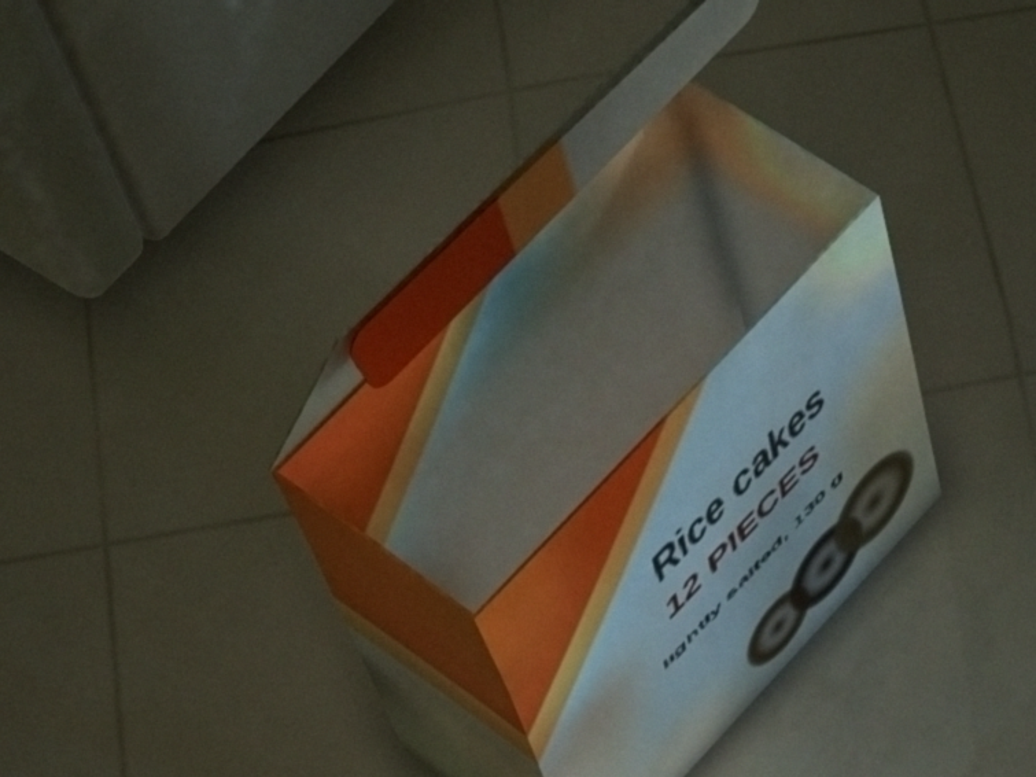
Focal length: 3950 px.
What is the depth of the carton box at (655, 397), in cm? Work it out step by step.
Real size ≈ 15.2 cm
Endpoints: (381, 699), (854, 180)
Size in pixels = √((854 - 381)² + (699 - 180)²) = 702 px
Depth = focal length × real size / size in pixels = 3950 × 15.2 / 702 = 85.5 cm
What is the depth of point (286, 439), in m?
0.77
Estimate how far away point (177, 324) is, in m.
0.96
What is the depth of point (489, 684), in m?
0.79
